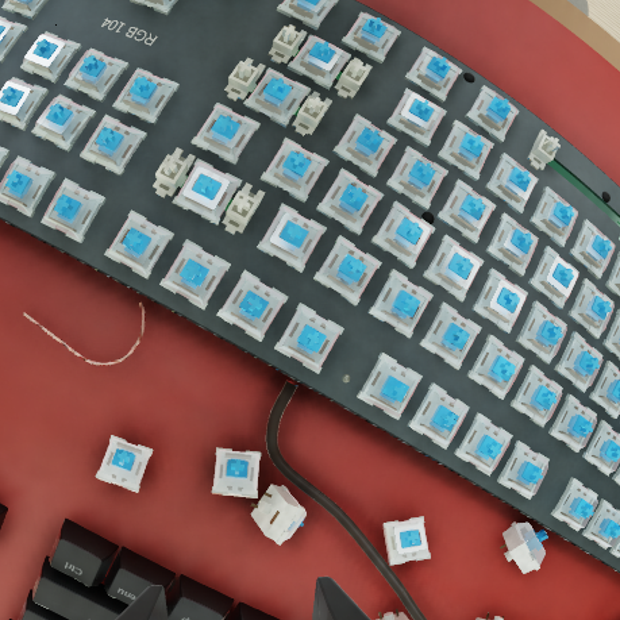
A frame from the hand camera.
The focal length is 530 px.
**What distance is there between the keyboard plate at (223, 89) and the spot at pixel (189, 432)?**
11.4 cm

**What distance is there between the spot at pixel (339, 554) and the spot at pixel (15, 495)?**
12.3 cm

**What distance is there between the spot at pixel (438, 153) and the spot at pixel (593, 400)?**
10.0 cm

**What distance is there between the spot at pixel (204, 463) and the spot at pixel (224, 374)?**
3.2 cm

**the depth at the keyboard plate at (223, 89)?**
15.7 cm

